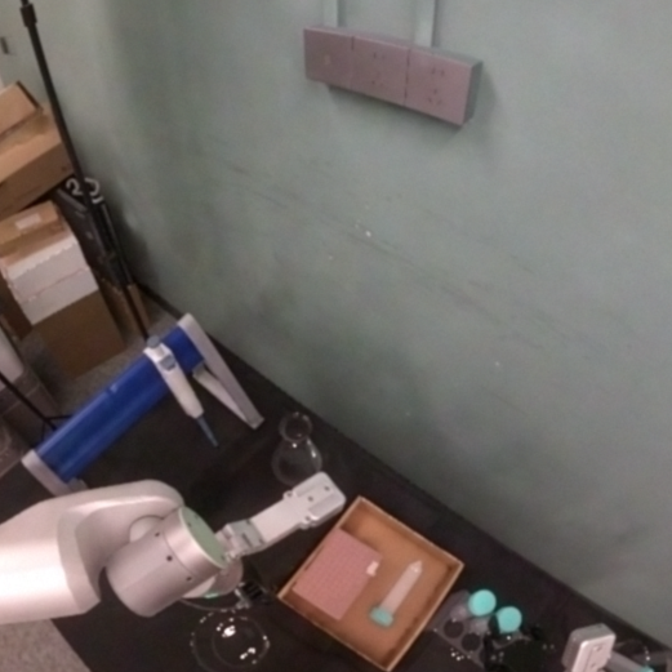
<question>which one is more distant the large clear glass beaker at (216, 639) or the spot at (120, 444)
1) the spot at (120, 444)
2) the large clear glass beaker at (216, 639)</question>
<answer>1</answer>
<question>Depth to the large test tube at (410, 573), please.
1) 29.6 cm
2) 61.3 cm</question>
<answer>2</answer>
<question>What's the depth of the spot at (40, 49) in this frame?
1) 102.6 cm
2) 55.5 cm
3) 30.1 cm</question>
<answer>2</answer>
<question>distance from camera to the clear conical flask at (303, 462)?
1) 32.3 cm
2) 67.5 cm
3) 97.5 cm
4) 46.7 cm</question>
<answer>2</answer>
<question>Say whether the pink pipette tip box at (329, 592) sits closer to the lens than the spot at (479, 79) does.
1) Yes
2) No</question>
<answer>2</answer>
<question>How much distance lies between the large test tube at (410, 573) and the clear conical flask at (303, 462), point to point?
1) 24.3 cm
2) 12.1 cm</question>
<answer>1</answer>
